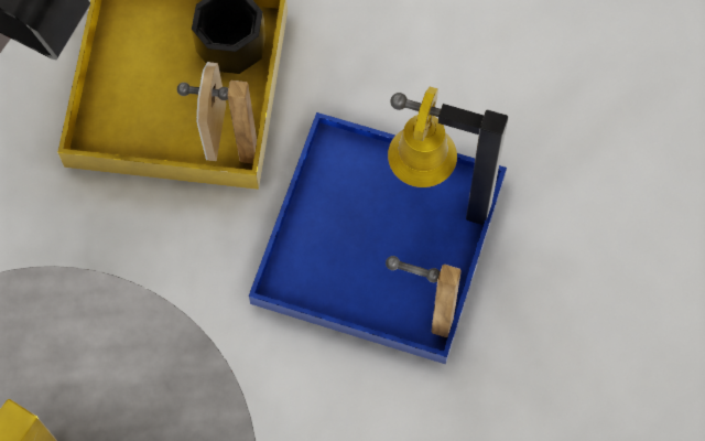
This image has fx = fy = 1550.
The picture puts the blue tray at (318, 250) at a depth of 883 mm.
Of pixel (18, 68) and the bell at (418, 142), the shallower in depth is the bell at (418, 142).
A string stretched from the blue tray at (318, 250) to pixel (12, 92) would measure 214 mm.
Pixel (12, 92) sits 932 mm from the camera.
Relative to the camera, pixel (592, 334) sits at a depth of 872 mm.
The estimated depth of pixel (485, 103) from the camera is 927 mm.
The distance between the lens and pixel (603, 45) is 940 mm.
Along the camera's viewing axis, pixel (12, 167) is 914 mm out.
